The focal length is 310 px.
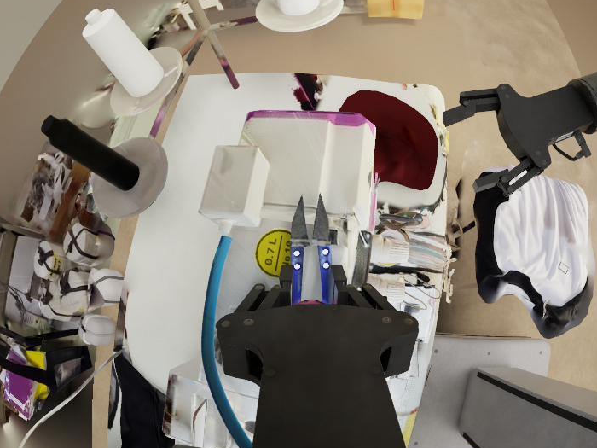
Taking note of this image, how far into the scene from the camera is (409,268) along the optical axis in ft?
1.42

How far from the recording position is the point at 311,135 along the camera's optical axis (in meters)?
0.24

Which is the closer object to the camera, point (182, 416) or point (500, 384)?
point (182, 416)

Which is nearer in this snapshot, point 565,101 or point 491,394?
point 565,101

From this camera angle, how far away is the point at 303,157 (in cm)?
23.1

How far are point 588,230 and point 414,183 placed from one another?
0.72 metres

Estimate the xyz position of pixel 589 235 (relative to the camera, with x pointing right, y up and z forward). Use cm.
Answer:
(88.7, -3.9, 63.5)

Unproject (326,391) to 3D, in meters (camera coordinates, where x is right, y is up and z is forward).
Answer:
(0.009, -0.054, 0.089)

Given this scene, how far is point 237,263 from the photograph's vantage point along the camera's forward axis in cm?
21.4

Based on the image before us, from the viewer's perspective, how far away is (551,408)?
356 millimetres

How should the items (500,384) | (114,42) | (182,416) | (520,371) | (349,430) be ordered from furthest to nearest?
1. (520,371)
2. (500,384)
3. (114,42)
4. (182,416)
5. (349,430)

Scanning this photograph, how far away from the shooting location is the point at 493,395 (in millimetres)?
586

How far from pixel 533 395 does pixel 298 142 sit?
0.66 meters

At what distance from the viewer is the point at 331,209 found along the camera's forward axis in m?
0.22

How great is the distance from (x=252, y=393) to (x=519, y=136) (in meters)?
0.30

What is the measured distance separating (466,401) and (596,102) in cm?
88.8

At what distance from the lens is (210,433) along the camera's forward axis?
0.17m
